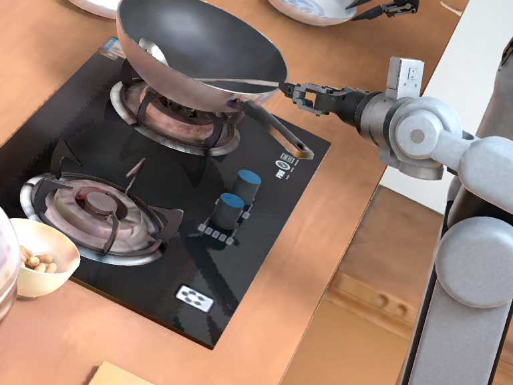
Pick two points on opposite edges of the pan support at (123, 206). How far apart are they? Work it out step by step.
Physical size: about 20.8 cm
Edge pixels: (34, 185), (181, 220)
Apparent size = sqrt((181 - 34)^2 + (220 - 185)^2) = 151 px
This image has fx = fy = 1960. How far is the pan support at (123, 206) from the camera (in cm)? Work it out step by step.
Depth = focal length * physical size / apparent size = 1960 * 20.8 / 151 = 270.0 cm
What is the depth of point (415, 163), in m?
2.545
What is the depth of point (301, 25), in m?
3.586
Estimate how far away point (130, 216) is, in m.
2.699
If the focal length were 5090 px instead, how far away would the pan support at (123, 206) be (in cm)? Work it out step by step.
Depth = focal length * physical size / apparent size = 5090 * 20.8 / 151 = 701.1 cm
